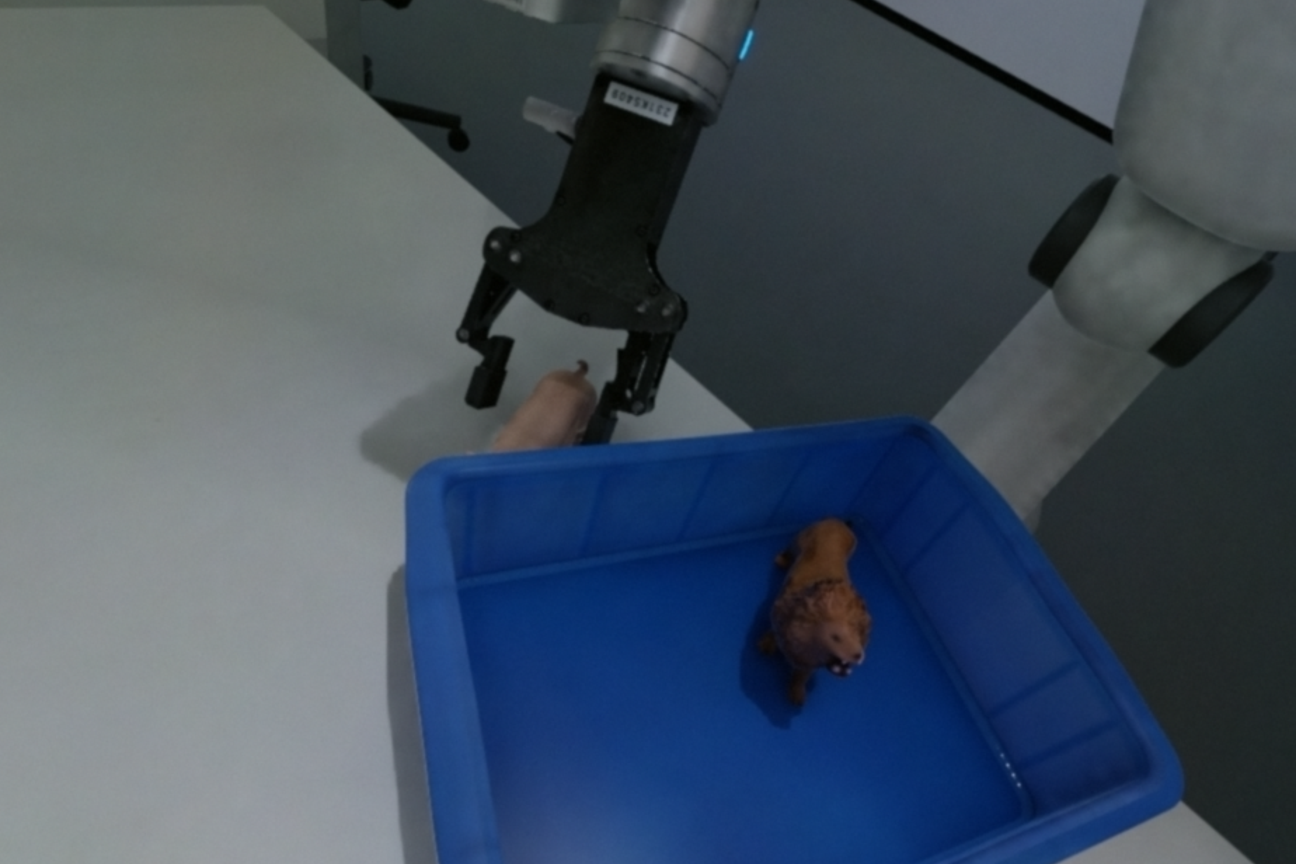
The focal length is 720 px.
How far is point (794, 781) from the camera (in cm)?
28.1
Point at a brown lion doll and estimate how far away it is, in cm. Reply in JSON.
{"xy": [802, 622], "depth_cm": 26.2}
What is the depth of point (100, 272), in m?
0.365
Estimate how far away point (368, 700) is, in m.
0.263
